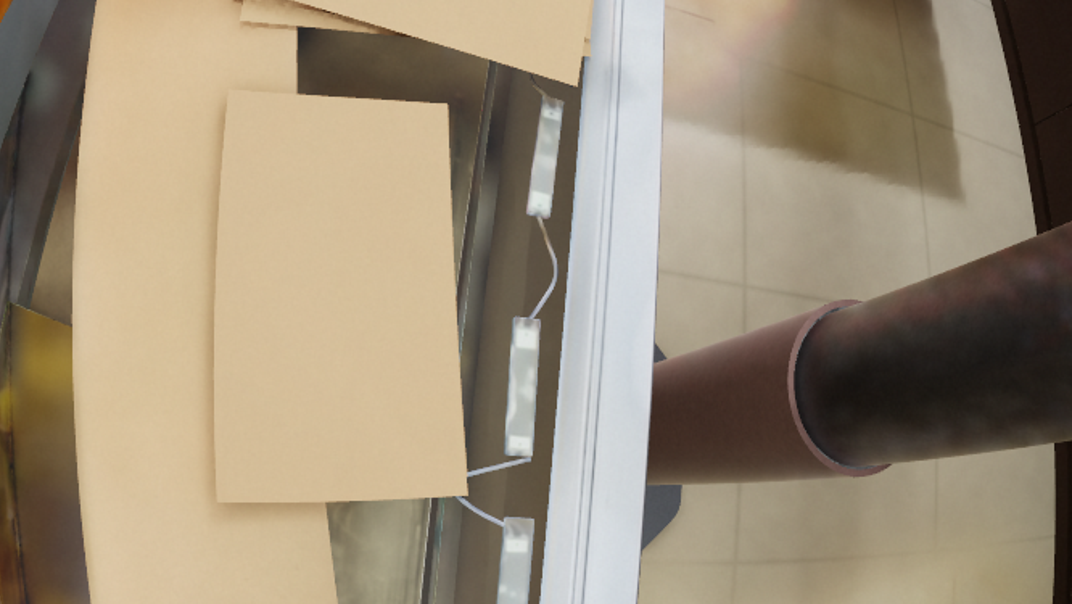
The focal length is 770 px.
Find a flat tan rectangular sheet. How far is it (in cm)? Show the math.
Location: (361, 231)
Endpoints: (215, 295), (455, 295)
Size in the image = 455 - 215 = 240 px
Physical size ≈ 10.7 cm
Distance = focal length * physical size / size in the image = 770 * 10.7 / 240 = 34.3 cm
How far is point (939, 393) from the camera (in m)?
0.51
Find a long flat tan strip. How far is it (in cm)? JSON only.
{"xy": [250, 595], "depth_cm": 27.3}
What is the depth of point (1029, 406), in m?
0.44
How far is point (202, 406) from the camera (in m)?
0.29
